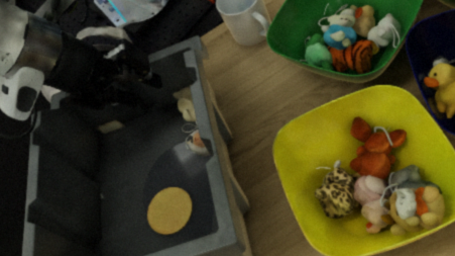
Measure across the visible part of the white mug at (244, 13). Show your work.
Physical size ≈ 7.3 cm
Opposite edges: (225, 23), (264, 3)
Apparent size = √((264 − 225)² + (23 − 3)²) = 44 px
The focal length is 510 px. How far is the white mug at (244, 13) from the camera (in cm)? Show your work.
Distance from the camera = focal length × physical size / apparent size = 510 × 7.3 / 44 = 84.6 cm
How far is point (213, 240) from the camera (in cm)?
54.0
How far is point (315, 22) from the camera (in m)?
0.854
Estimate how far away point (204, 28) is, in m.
1.146
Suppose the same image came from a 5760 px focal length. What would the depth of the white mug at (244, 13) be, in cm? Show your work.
Distance from the camera = focal length × physical size / apparent size = 5760 × 7.3 / 44 = 955.6 cm
